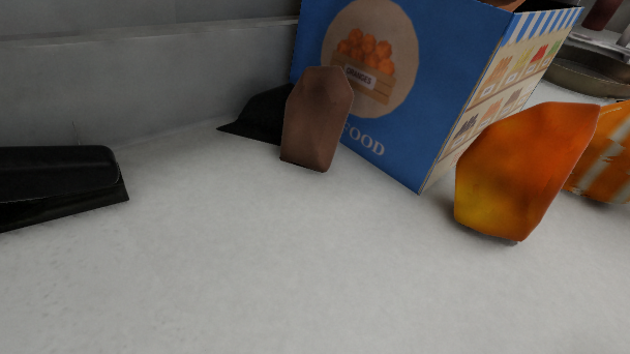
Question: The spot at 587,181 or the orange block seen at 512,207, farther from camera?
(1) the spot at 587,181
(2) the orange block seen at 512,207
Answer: 1

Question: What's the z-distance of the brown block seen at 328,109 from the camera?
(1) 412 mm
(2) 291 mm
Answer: 2

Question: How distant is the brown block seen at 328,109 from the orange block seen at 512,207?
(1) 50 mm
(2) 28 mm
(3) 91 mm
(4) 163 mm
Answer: 4

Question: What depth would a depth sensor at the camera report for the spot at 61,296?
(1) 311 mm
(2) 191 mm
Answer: 2

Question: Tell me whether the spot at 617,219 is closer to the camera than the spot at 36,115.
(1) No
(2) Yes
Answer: 1

